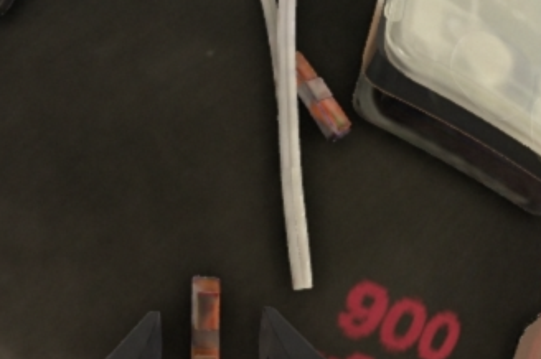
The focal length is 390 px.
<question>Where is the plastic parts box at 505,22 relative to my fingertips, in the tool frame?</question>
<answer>The TCP reaches the plastic parts box at 505,22 after a tool-frame translation of 10.5 cm to the right, 9.8 cm up and 3.5 cm forward.</answer>
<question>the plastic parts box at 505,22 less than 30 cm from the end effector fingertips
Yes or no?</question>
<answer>Yes.</answer>
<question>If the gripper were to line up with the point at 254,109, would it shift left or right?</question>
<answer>From what I can see, right.</answer>
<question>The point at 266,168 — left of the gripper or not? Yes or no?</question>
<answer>No.</answer>
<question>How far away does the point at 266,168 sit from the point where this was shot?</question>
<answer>Estimated at 13.6 cm.</answer>
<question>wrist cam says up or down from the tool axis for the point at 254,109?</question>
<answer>It has to go up to point at the point at 254,109.</answer>
